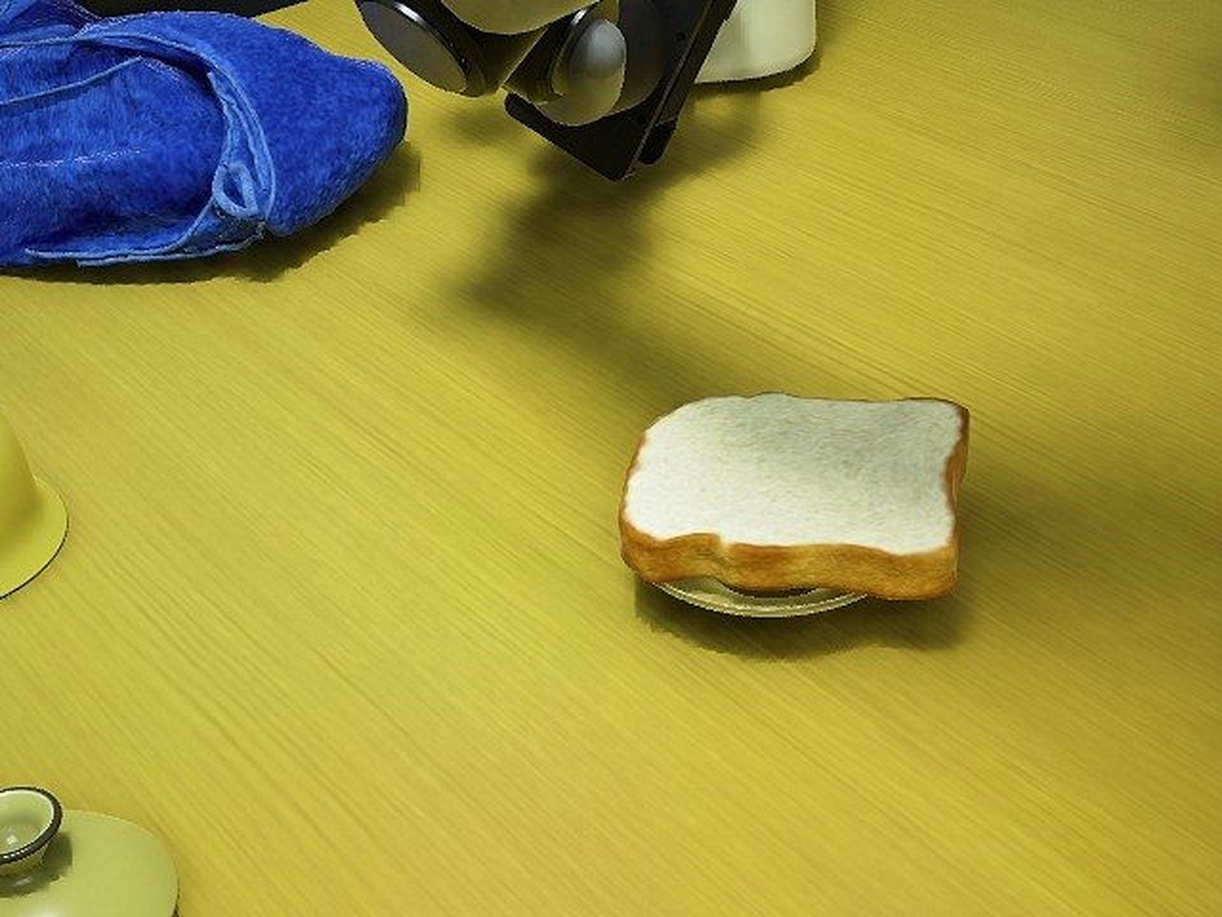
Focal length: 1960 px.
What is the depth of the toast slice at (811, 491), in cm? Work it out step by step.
True span ≈ 10.1 cm
Opposite edges: (626, 479), (956, 501)
Span in the image = √((956 − 626)² + (501 − 479)²) = 331 px
Depth = focal length × true span / span in the image = 1960 × 10.1 / 331 = 59.8 cm
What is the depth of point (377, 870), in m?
0.53
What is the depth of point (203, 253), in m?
0.82
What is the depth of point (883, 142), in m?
0.90
